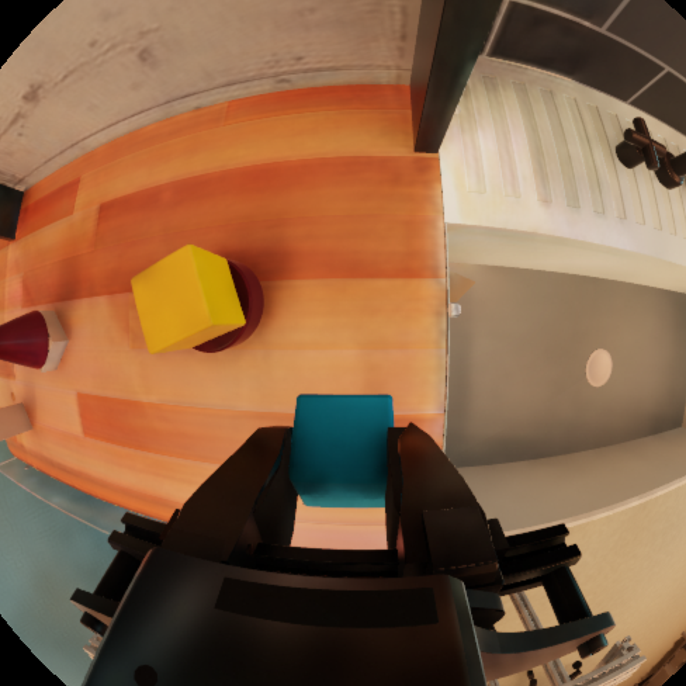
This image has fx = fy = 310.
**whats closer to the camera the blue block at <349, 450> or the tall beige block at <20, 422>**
blue block

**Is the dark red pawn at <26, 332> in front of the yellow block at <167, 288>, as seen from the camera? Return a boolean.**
False

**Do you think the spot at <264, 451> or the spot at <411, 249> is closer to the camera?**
spot at <264, 451>

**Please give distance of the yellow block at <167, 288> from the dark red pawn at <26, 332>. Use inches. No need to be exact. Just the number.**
5

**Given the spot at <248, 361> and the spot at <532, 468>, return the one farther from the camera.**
spot at <532, 468>

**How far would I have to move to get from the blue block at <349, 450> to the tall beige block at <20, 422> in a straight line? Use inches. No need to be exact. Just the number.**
11

